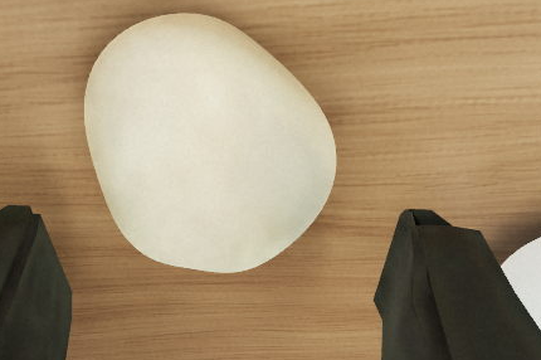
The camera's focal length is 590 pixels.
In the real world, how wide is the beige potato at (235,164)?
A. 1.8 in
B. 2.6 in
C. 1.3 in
A. 1.8 in
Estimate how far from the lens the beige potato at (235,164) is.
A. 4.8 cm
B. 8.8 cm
B. 8.8 cm
